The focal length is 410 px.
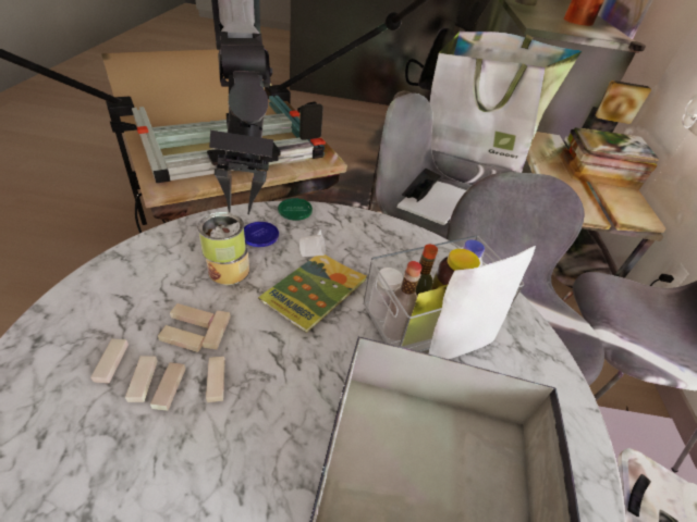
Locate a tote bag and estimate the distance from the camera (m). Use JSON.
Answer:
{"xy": [500, 109], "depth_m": 1.772}

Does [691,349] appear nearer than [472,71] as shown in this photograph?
Yes

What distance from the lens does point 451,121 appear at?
185.5 cm

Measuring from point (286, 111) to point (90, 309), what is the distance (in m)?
0.988

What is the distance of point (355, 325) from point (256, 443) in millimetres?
280

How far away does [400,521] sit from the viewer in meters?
0.558

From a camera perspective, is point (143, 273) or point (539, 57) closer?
point (143, 273)

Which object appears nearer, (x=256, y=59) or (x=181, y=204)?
(x=256, y=59)

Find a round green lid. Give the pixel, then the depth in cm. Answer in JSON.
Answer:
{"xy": [302, 212], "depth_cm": 104.1}

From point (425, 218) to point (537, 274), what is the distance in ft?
1.466

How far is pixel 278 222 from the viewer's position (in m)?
1.008

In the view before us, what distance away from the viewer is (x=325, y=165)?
1.290m

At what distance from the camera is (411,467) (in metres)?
0.612

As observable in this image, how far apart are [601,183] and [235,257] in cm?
188.9

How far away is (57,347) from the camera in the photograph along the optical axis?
696 millimetres

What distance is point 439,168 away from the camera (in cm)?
188.7

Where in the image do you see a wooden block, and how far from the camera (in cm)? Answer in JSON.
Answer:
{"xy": [172, 378], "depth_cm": 66.1}

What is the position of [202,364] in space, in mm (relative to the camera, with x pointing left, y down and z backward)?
(250, 178, -702)

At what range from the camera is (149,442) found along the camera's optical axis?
60.1 cm

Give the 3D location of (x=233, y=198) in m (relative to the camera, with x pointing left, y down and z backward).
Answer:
(0.335, -0.182, -1.197)
